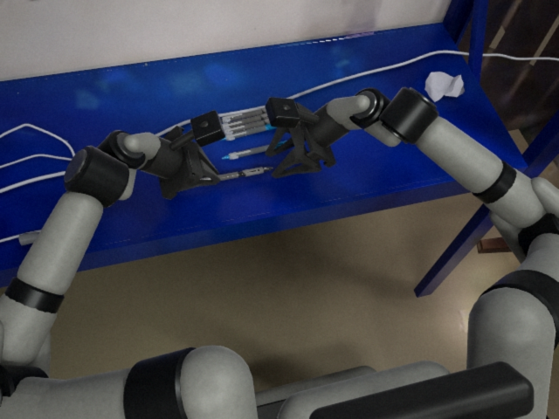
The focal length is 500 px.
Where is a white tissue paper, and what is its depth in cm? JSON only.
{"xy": [435, 85], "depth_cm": 99.4}
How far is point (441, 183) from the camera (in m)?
0.911
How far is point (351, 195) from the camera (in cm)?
88.5
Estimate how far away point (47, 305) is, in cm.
59.4
